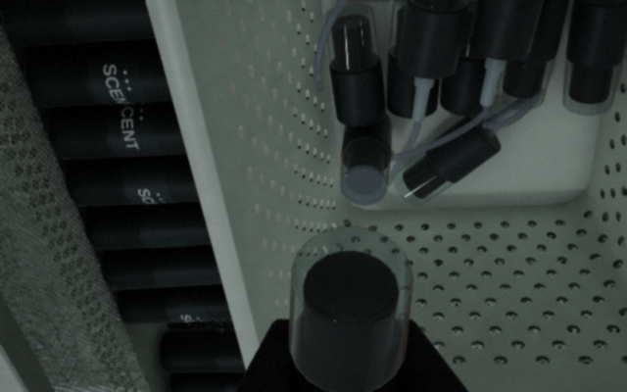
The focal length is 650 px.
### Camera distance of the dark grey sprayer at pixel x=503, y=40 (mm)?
Around 206 mm.

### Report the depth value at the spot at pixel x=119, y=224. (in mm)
Depth: 270 mm.

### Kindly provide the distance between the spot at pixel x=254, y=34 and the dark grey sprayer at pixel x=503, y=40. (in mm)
~78 mm

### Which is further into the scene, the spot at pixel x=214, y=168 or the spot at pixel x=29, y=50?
That's the spot at pixel x=29, y=50.

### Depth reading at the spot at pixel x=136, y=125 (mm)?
It's about 238 mm away.

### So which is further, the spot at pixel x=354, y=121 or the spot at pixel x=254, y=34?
The spot at pixel x=354, y=121, it's more distant.

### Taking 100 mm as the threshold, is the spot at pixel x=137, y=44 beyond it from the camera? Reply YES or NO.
YES

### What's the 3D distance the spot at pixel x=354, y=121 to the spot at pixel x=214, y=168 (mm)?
I get 82 mm.

